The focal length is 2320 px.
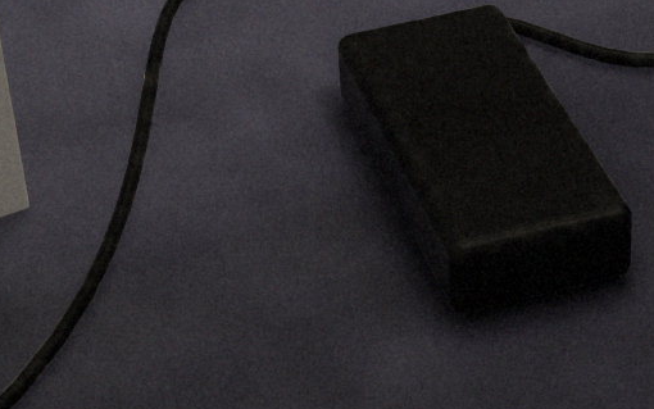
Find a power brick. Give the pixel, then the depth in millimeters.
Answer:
(459, 110), 952 millimeters

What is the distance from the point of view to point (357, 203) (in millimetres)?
965

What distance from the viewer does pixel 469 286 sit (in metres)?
0.89

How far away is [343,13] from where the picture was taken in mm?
1078

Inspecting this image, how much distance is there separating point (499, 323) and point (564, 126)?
0.09 m

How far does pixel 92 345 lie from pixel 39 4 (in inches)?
9.87

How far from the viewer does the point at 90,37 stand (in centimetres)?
107.5

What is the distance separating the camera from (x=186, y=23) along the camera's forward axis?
1.08 meters

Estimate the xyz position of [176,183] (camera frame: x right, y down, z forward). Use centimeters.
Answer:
(-6.4, -0.9, 98.3)

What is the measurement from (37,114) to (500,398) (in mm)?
276

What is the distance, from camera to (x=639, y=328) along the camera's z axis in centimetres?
89.4

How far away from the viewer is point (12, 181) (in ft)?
3.16

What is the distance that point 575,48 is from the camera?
103.5 centimetres

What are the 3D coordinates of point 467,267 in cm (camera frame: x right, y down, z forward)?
(5.4, 2.4, 88.7)

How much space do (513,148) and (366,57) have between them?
9.0 centimetres
